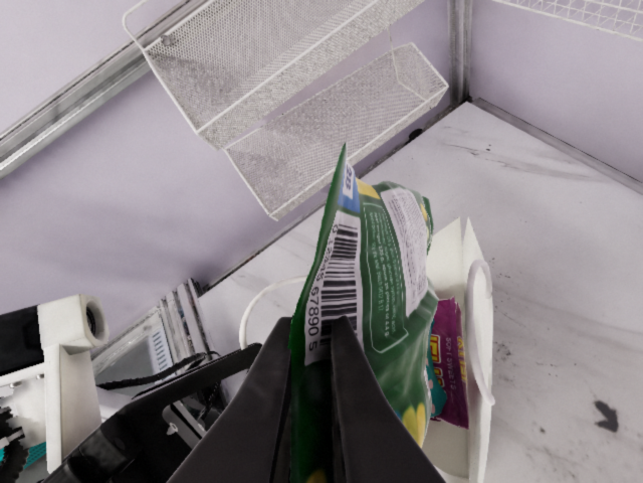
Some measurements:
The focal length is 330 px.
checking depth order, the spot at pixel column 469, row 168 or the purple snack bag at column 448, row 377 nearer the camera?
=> The purple snack bag at column 448, row 377
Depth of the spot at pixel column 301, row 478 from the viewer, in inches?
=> 3.2 in
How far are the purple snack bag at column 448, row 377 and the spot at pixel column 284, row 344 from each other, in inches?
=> 12.4 in
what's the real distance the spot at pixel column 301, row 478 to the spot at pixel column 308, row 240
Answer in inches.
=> 23.2 in
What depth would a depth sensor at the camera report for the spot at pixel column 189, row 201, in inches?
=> 23.7 in
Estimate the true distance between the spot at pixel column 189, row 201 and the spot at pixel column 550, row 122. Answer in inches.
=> 25.8 in
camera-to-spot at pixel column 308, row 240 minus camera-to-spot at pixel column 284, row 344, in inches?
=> 23.0 in
